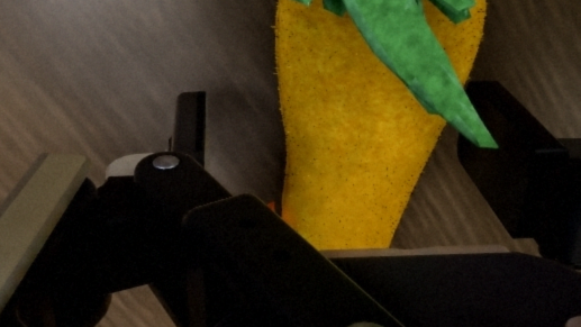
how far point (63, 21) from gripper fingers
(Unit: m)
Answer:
0.071 m
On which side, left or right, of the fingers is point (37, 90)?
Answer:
Left
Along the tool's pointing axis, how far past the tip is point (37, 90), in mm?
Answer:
8 mm
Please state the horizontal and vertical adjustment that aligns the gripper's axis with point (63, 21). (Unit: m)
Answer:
Left by 0.067 m, up by 0.021 m
